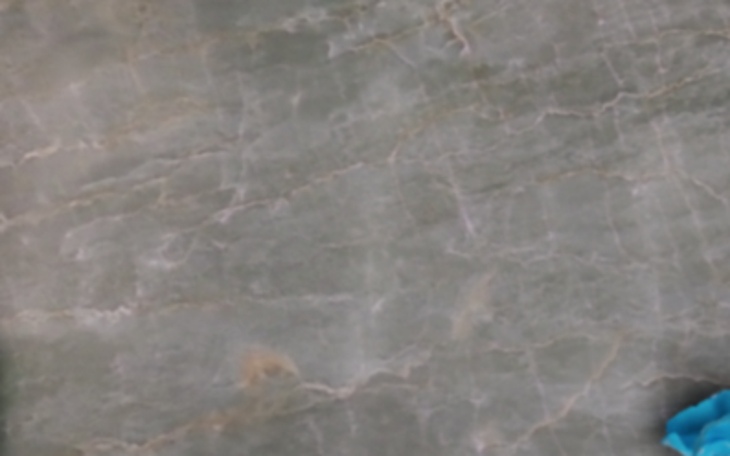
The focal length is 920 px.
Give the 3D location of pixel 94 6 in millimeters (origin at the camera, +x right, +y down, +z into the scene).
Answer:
(-99, -81, 333)

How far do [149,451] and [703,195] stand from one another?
21.3 centimetres

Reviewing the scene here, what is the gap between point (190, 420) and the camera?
0.317 m

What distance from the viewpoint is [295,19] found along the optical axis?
0.333 meters

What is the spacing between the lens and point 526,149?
1.076 ft

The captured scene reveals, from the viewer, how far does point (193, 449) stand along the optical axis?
31.6 cm

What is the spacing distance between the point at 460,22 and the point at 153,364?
6.44 inches

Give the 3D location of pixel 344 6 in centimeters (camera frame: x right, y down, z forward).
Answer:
(-0.7, -8.1, 33.3)

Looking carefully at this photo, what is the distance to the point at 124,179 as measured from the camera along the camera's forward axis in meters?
0.326

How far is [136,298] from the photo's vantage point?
322 millimetres

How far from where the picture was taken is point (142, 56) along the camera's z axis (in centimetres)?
33.1

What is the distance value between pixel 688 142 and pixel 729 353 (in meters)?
0.075

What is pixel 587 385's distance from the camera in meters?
0.319

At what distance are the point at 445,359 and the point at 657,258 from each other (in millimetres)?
82

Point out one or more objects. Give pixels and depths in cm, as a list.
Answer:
- blue paper scrap [710, 433]: 29.3 cm
